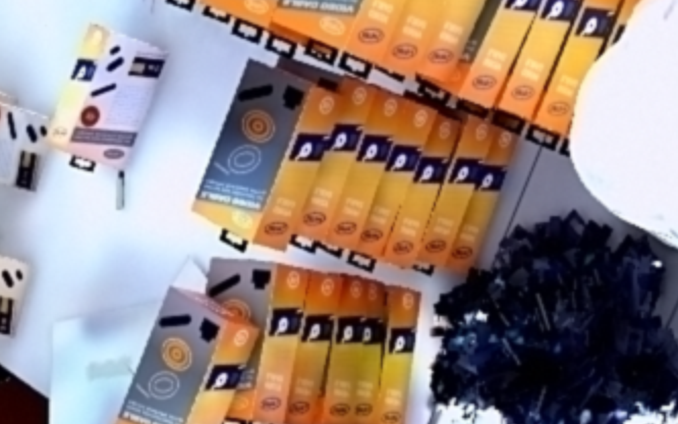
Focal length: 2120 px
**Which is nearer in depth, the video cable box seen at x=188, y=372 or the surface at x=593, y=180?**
surface at x=593, y=180

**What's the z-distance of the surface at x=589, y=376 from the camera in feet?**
6.8

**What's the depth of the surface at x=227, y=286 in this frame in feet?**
7.0

